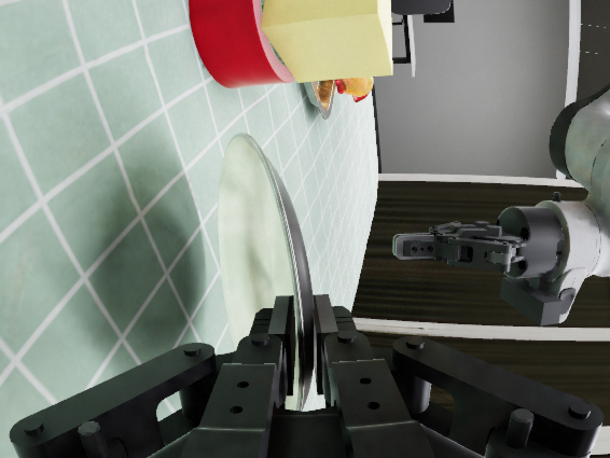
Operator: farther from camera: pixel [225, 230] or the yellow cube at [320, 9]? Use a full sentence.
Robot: Between pixel [225, 230] and the yellow cube at [320, 9], the object deeper in the scene is pixel [225, 230].
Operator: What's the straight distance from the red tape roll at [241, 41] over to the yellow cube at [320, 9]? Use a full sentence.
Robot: The distance from the red tape roll at [241, 41] to the yellow cube at [320, 9] is 50mm.
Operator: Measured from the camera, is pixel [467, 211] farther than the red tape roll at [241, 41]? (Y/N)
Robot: Y
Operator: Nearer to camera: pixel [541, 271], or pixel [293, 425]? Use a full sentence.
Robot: In this photo, of pixel [541, 271] and pixel [293, 425], the one closer to the camera is pixel [293, 425].
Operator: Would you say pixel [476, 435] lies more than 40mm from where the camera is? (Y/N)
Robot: Y
